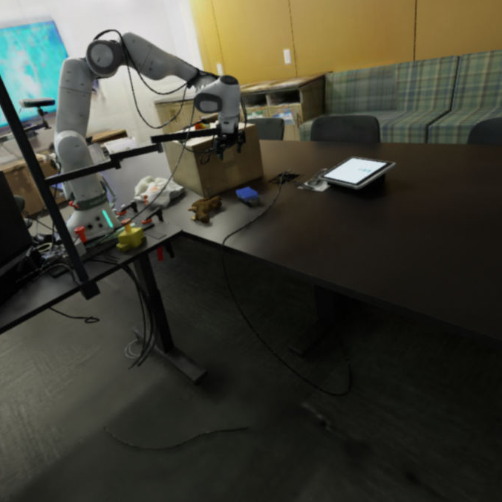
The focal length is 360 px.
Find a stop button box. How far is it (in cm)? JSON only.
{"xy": [128, 242], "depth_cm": 132.8}
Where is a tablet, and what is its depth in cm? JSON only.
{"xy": [371, 170], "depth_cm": 144.0}
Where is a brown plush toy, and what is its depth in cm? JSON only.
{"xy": [201, 204], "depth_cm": 156.7}
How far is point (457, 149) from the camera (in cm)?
162.4
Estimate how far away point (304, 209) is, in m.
1.43
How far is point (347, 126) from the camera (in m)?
2.14
